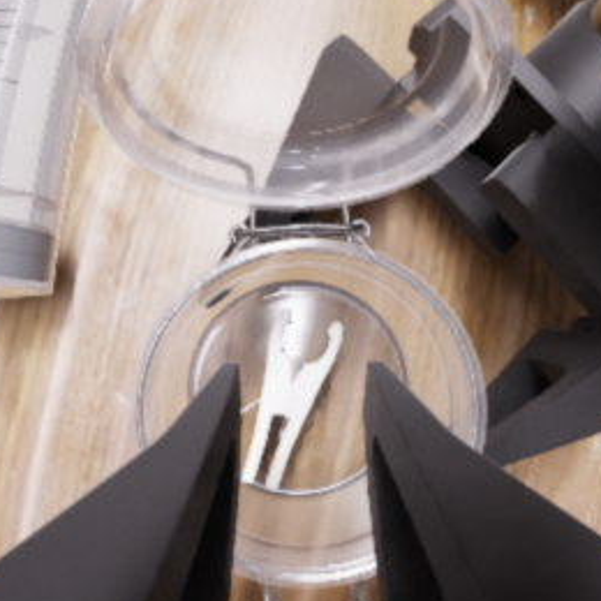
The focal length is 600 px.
Before grasping, in my camera's picture, do I need to go up or down to point straight at the clear syringe seen at (17, 160)? Answer in JSON.
Answer:
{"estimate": "up"}
Left or right of the gripper: the point at (537, 350)? Answer in JSON.
Answer:
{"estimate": "right"}
Where does the clear syringe seen at (17, 160) sit, left or right, with respect to the gripper? Answer in JSON.
Answer:
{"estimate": "left"}
